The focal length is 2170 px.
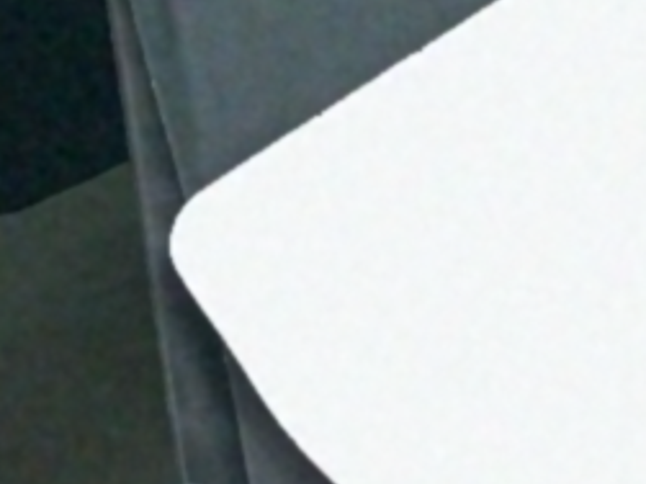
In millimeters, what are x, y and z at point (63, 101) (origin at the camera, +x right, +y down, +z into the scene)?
(-138, -75, 1167)

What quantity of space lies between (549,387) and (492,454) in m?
0.021

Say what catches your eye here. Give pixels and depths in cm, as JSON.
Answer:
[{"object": "rectangular plate", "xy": [621, 145], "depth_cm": 51.1}]

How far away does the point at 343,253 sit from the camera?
50.4 centimetres

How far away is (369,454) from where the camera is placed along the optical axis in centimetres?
45.6

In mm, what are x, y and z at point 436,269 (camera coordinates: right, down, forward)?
(26, 6, 497)

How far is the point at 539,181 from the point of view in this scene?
508 millimetres

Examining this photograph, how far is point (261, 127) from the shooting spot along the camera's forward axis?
1.754 feet

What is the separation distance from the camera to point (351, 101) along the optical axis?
0.519 meters

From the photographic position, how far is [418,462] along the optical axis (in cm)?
46.5

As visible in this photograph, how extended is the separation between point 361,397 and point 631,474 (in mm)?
63

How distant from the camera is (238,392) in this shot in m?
0.483

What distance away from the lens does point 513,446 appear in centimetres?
46.4

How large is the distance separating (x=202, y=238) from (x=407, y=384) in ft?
0.198
